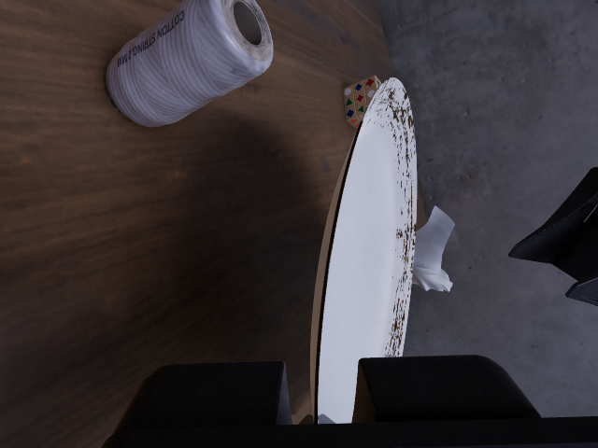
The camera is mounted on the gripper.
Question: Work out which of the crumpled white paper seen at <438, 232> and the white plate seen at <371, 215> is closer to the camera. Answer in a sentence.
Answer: Comparing the crumpled white paper seen at <438, 232> and the white plate seen at <371, 215>, the smaller distance from the camera belongs to the white plate.

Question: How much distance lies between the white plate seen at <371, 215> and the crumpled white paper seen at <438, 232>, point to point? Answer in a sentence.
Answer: The straight-line distance between the white plate seen at <371, 215> and the crumpled white paper seen at <438, 232> is 0.244 m.

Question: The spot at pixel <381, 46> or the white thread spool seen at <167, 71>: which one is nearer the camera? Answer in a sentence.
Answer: Between the white thread spool seen at <167, 71> and the spot at pixel <381, 46>, the nearer to the camera turns out to be the white thread spool seen at <167, 71>.

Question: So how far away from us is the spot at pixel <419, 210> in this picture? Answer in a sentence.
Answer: The spot at pixel <419, 210> sits 0.835 m from the camera.

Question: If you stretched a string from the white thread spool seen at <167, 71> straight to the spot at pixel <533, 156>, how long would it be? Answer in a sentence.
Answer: The real-world distance between the white thread spool seen at <167, 71> and the spot at pixel <533, 156> is approximately 0.811 m.

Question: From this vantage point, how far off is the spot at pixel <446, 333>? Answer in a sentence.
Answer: The distance between the lens and the spot at pixel <446, 333> is 0.915 m.

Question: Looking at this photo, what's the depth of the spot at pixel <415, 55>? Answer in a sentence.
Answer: Along the camera's viewing axis, the spot at pixel <415, 55> is 0.824 m out.

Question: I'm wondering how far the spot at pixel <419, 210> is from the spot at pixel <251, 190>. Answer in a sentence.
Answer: The segment joining the spot at pixel <251, 190> and the spot at pixel <419, 210> has a length of 0.615 m.

